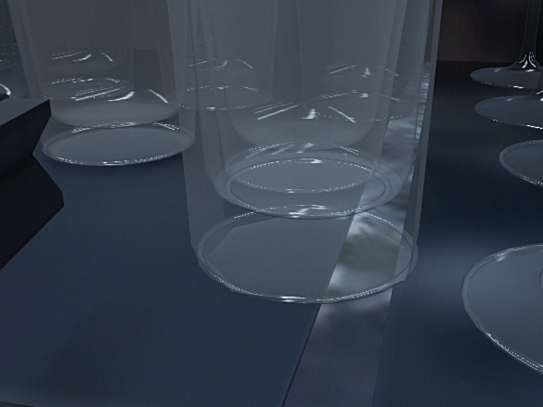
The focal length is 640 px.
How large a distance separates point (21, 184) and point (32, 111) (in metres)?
0.012

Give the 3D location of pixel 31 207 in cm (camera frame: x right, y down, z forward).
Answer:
(-4.0, 0.1, 10.9)

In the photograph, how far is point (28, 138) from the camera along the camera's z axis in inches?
4.29

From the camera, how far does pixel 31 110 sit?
10.7cm

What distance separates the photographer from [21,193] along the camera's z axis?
0.109m

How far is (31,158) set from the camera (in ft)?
0.383

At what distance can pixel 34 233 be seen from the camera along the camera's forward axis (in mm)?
108

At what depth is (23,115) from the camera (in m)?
0.104

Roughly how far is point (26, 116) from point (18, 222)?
17 millimetres

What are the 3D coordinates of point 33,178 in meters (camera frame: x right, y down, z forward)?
(-0.041, -0.004, 0.114)

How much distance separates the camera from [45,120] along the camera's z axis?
4.45 inches

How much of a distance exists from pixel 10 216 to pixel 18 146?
1.2 centimetres

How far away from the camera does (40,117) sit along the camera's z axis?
0.110 metres
